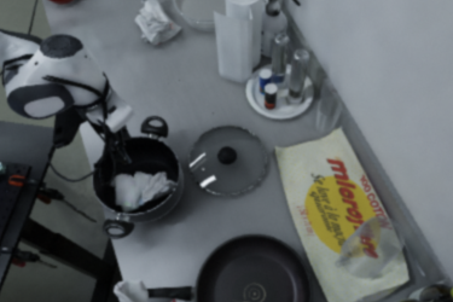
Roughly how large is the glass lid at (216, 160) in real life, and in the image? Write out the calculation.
Real size ≈ 24.7 cm
Edge pixels: (188, 160), (266, 160)
Size in the image = 266 − 188 = 78 px
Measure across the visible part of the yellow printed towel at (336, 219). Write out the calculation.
Real size ≈ 26.8 cm
Edge pixels: (298, 235), (380, 202)
Size in the image = √((380 − 298)² + (235 − 202)²) = 88 px
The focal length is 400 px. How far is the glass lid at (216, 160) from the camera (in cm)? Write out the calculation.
Depth = focal length × real size / size in the image = 400 × 24.7 / 78 = 126.7 cm
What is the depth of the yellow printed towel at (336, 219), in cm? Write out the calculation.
Depth = focal length × real size / size in the image = 400 × 26.8 / 88 = 121.8 cm
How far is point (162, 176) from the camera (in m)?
1.123
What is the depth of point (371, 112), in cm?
109.8
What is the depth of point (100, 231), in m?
2.116
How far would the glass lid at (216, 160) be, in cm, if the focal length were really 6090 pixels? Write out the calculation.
Depth = focal length × real size / size in the image = 6090 × 24.7 / 78 = 1928.5 cm
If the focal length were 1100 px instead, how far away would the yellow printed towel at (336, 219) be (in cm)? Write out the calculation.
Depth = focal length × real size / size in the image = 1100 × 26.8 / 88 = 335.0 cm
